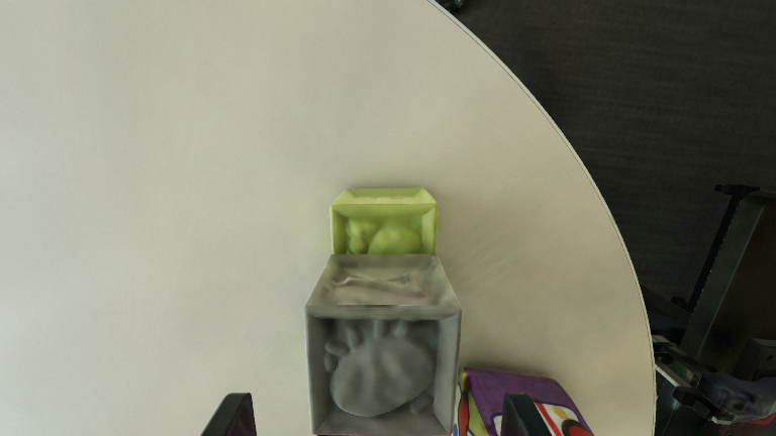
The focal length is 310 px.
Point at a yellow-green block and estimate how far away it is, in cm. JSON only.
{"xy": [354, 234], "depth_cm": 15.7}
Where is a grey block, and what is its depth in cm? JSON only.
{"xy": [356, 367], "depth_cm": 11.0}
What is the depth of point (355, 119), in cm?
19.3
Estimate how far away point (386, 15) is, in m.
0.179
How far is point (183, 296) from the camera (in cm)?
22.4
